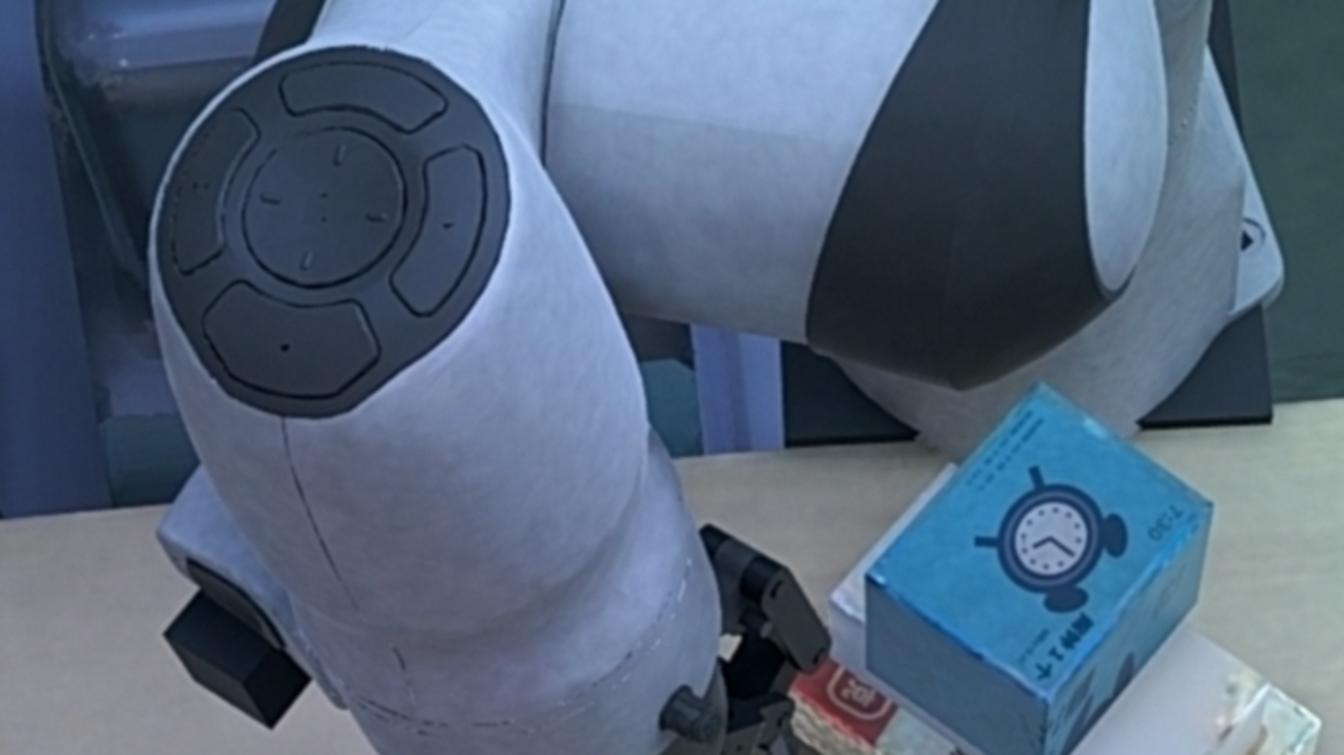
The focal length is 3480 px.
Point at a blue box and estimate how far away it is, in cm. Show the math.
Location: (1057, 621)
Endpoints: (927, 712), (1143, 453)
Apparent size = sqrt((1143 - 927)**2 + (712 - 453)**2) = 337 px
Real size ~ 10.4 cm
Depth = focal length * real size / apparent size = 3480 * 10.4 / 337 = 107.4 cm
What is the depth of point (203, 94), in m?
1.29
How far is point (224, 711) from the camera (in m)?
1.19
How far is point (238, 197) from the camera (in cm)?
64.3
